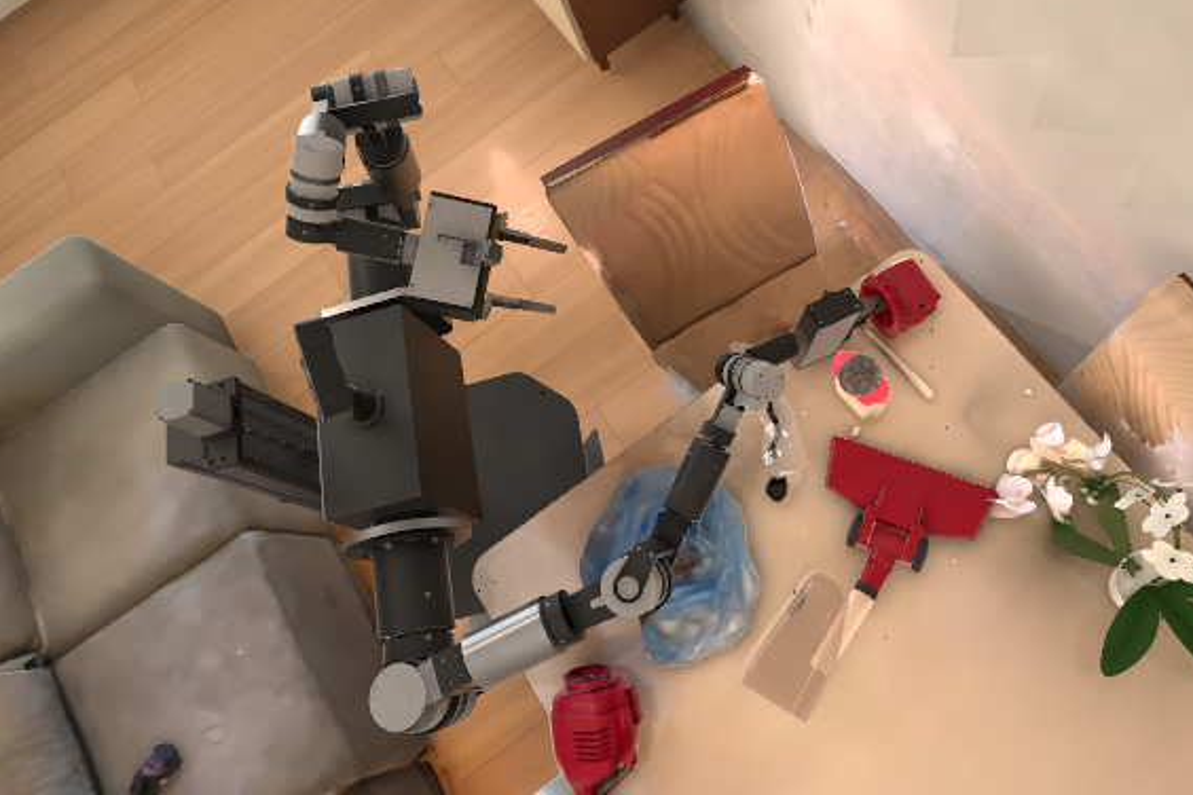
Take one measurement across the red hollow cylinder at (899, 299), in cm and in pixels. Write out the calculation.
Actual span ≈ 10.5 cm
Endpoints: (879, 272), (919, 325)
Apparent span = √((919 - 879)² + (325 - 272)²) = 66 px
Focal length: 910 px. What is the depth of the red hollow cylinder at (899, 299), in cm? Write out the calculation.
Depth = focal length · actual span / apparent span = 910 · 10.5 / 66 = 144.8 cm
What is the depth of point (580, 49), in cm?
259.8
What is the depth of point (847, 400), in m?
1.482
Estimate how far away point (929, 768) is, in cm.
129.7
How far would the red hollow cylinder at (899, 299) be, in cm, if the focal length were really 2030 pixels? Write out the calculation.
Depth = focal length · actual span / apparent span = 2030 · 10.5 / 66 = 323.0 cm
